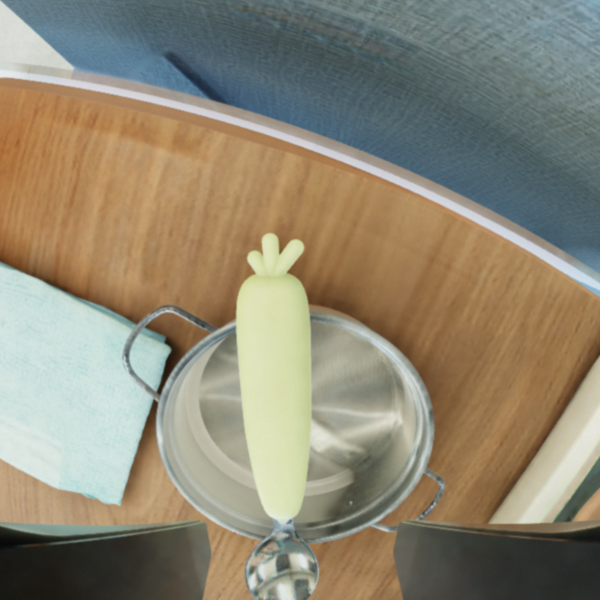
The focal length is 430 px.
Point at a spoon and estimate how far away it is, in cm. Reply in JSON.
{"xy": [276, 383], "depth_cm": 12.2}
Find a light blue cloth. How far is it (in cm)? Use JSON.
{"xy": [74, 390], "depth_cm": 16.8}
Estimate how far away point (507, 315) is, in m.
0.16
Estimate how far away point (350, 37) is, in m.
0.16
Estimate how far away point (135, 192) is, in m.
0.15
